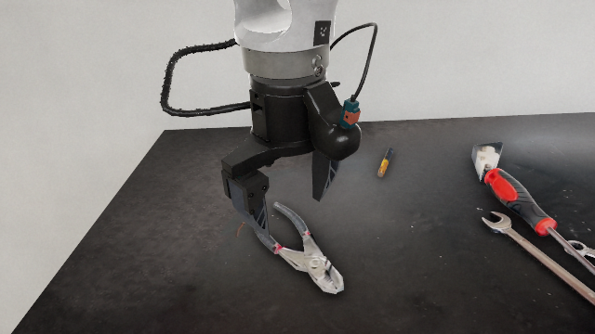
Next, the distance between the slip joint pliers @ [321, 266] and the large silver wrench @ [571, 281]. Answer in centimetres.
About 24.8 centimeters apart.
Not the pixel distance, the real one: how far is the surface at [282, 61] from the surface at [322, 160] (centimetres)?
Just about 15.9 centimeters.
Would you say the surface at [272, 238] is behind the surface at [290, 109], depth-wise, from the camera's view? Return a boolean.
True
Could you estimate how far the large silver wrench @ [571, 281] is from the camera (centimetres)?
Approximately 38.2 centimeters.
